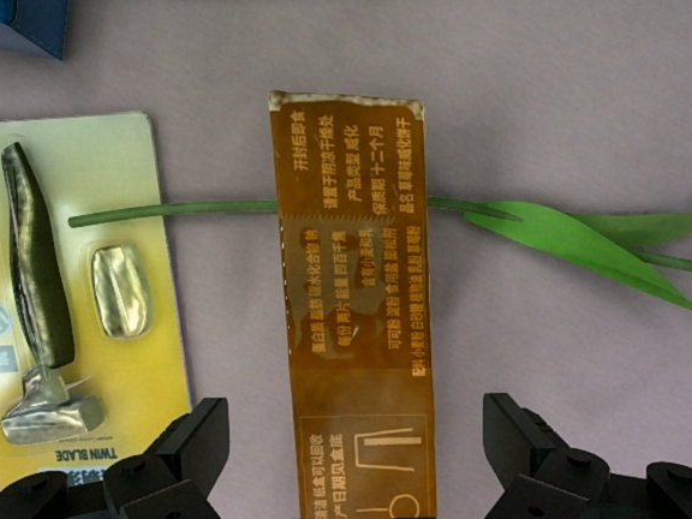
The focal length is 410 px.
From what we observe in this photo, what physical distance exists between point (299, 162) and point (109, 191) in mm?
107

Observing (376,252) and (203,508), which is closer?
(203,508)

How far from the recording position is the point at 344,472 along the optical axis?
14.2cm

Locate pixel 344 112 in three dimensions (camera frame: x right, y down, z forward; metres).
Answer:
(0.000, -0.045, 0.127)

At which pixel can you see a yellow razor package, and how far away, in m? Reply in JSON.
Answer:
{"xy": [117, 340], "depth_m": 0.183}

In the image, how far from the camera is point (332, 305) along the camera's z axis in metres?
0.135

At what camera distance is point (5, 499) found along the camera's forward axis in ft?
0.279

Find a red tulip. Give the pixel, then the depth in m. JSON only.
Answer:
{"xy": [530, 228], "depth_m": 0.179}

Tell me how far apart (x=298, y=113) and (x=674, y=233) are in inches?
6.75

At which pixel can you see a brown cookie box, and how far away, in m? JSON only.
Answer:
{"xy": [377, 376], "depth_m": 0.138}

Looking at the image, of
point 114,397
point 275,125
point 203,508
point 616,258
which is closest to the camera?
point 203,508

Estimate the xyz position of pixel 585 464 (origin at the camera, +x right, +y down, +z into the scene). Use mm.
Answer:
(52, 45, 90)

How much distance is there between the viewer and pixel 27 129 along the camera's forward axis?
18.4 centimetres

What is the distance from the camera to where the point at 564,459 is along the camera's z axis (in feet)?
0.306

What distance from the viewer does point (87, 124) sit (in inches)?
7.23

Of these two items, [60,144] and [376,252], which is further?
[60,144]

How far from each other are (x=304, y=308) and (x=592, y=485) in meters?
0.087

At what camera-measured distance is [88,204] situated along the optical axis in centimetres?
18.6

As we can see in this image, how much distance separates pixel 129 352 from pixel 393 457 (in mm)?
129

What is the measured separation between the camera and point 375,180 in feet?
0.427
